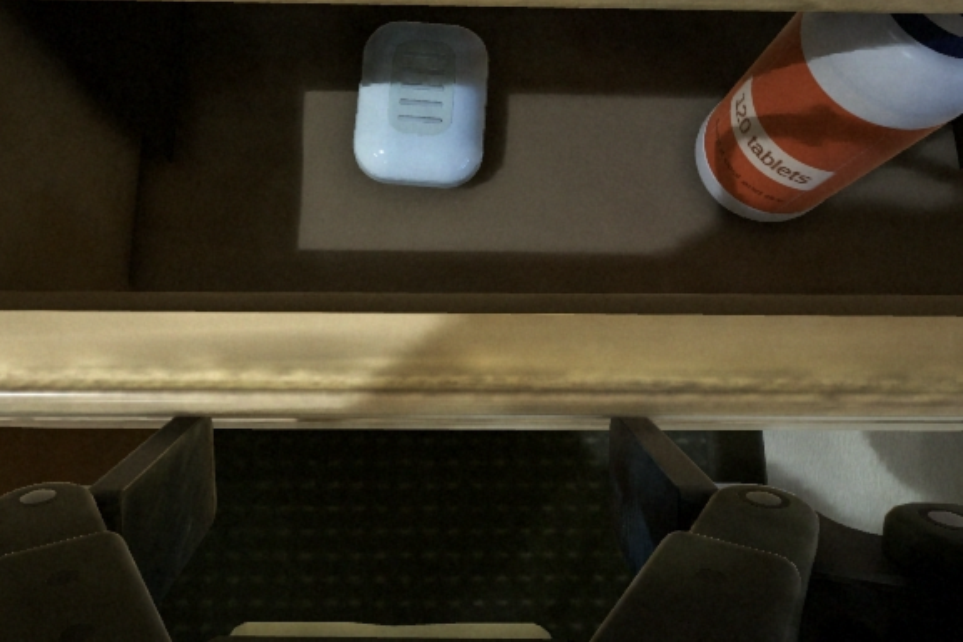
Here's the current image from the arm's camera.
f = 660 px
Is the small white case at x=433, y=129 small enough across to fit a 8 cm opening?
Yes

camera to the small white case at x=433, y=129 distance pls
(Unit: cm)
22

